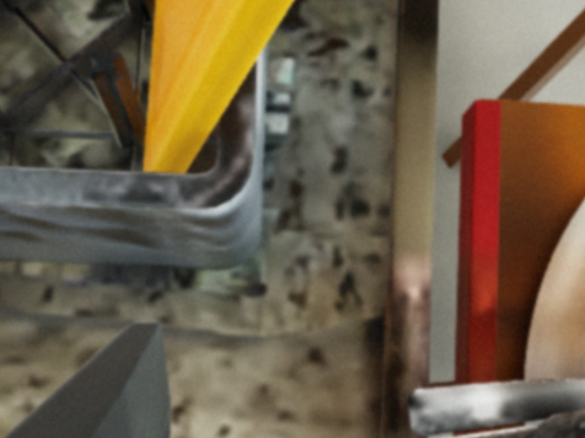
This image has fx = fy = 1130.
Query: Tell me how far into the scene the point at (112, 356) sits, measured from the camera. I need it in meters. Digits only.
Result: 0.11
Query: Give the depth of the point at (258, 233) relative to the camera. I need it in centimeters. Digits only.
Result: 43
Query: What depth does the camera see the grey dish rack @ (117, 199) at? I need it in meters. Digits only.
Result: 0.34
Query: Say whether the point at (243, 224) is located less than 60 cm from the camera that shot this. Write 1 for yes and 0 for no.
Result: 1
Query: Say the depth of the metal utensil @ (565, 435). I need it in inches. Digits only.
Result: 16
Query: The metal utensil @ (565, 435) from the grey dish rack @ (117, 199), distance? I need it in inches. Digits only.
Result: 7
